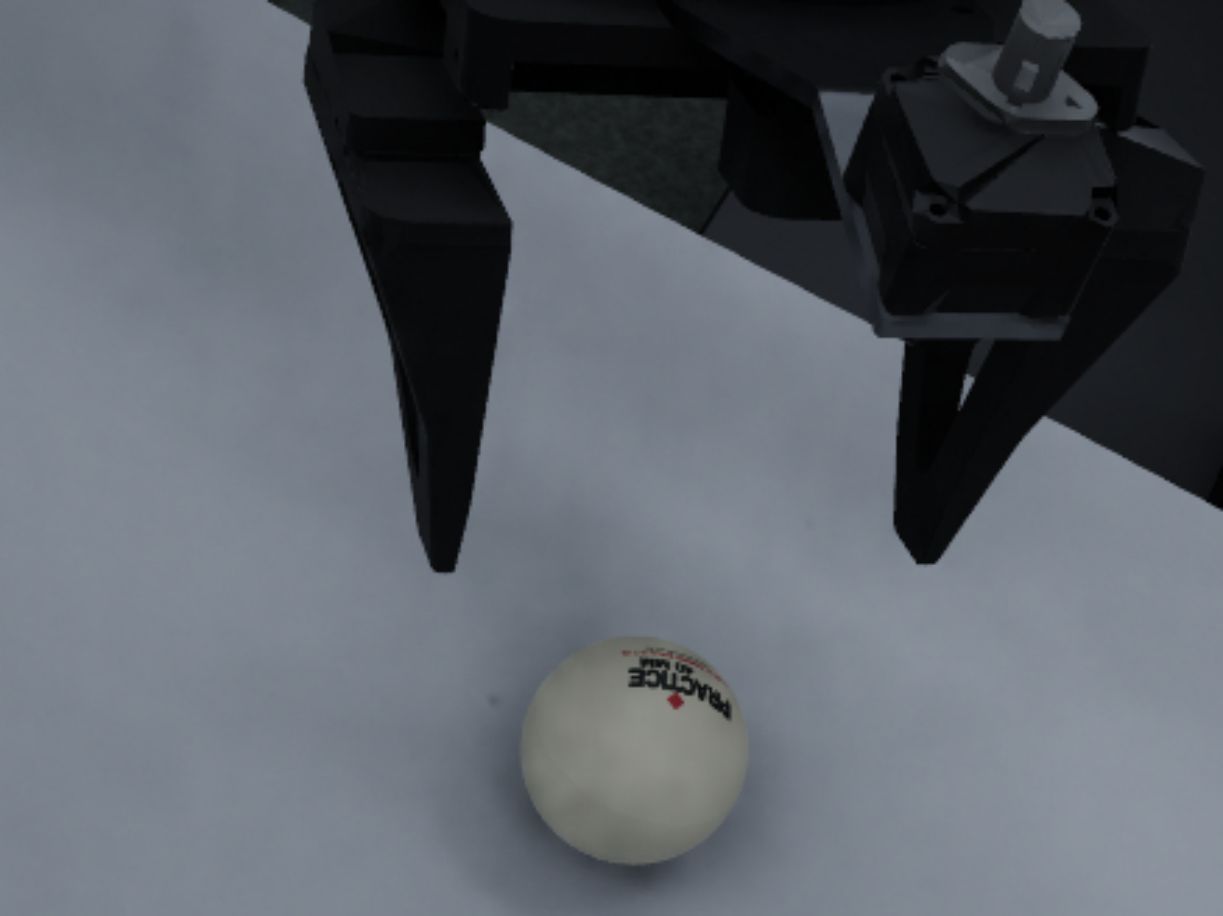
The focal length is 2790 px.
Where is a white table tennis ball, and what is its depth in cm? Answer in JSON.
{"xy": [677, 747], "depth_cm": 47.2}
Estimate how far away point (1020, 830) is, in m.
0.525
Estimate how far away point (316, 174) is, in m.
0.568
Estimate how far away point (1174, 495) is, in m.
0.578
